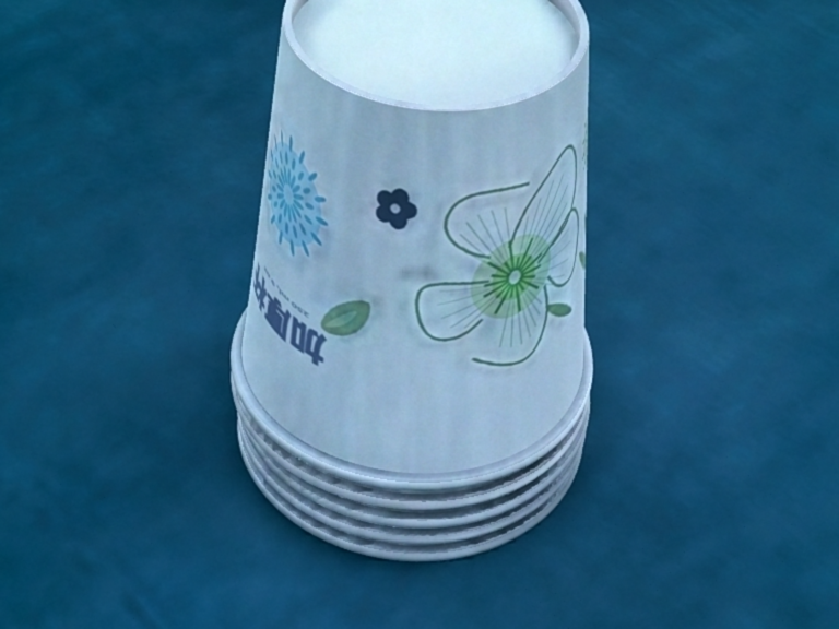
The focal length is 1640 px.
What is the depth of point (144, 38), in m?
0.452
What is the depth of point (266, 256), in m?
0.301
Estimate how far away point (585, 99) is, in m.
0.281
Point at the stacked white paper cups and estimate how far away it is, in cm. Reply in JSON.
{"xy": [463, 146], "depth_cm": 26.4}
